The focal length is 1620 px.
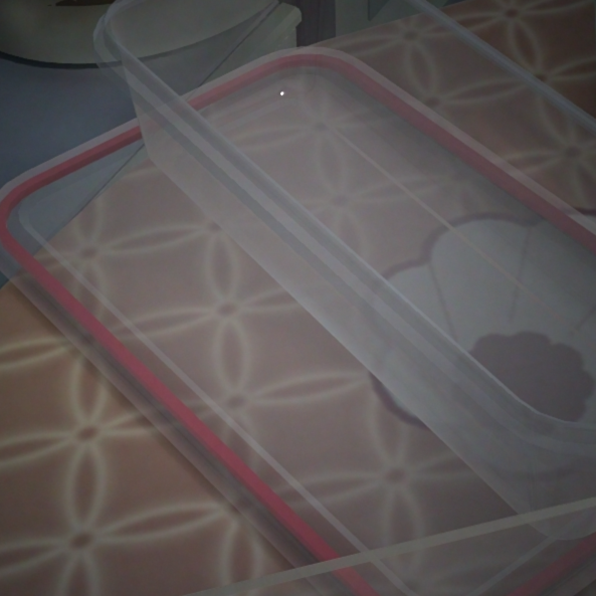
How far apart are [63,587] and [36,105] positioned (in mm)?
682

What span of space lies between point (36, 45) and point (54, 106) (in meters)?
0.05

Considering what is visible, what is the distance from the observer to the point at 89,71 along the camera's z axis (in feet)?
3.52

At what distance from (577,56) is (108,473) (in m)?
0.23

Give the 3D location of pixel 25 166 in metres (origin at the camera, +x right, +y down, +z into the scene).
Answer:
(-0.169, -0.082, 1.005)

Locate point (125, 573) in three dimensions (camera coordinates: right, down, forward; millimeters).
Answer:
(-44, 70, 410)

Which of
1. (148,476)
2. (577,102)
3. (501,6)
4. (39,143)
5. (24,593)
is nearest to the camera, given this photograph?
(24,593)

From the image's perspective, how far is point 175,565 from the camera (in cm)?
41.1

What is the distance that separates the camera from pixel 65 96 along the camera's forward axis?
1055 millimetres

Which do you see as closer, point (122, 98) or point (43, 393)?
point (43, 393)

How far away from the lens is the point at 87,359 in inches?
18.25

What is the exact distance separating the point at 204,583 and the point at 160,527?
0.02 meters

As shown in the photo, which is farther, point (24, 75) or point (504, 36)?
point (24, 75)

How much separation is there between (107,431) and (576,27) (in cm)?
23.9

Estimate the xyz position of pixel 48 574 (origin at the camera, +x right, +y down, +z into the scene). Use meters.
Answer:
(-0.063, 0.070, 0.410)

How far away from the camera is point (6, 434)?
44.4 cm

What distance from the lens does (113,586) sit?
407 mm

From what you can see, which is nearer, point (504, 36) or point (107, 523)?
point (107, 523)

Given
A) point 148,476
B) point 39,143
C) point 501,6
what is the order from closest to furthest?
point 148,476 < point 501,6 < point 39,143

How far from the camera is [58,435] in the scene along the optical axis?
443mm

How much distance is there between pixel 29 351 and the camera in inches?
18.36

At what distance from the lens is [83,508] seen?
425mm

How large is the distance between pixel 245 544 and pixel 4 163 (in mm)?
634
